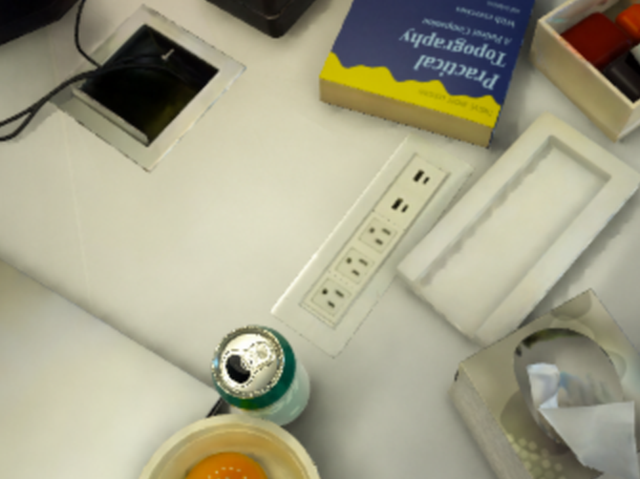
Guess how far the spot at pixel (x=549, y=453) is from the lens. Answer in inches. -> 18.3 inches or so.
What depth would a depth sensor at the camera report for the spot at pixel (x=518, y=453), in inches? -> The depth is 18.4 inches.
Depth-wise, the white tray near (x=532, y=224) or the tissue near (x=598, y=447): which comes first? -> Looks like the tissue.
